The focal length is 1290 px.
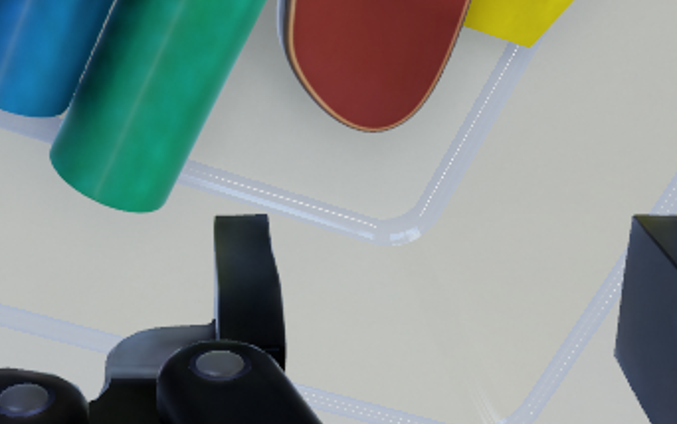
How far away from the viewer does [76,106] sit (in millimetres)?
281

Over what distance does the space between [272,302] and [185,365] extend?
0.068ft

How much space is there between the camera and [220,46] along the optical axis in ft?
0.887

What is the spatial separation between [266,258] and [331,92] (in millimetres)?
150

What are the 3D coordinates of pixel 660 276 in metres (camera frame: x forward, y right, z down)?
(0.160, 0.038, 0.008)

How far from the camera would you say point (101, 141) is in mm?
277

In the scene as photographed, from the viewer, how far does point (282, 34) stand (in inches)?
11.51

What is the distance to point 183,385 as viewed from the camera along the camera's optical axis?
0.392ft

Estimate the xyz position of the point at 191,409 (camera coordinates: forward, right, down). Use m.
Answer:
(0.116, -0.013, 0.018)

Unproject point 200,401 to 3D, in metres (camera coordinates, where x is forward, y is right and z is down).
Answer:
(0.117, -0.013, 0.017)

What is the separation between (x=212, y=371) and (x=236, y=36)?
0.159 metres

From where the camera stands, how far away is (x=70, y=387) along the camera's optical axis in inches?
4.66

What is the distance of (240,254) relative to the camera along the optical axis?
154 mm

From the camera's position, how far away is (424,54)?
29.9 cm

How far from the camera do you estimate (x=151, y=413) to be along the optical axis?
126mm
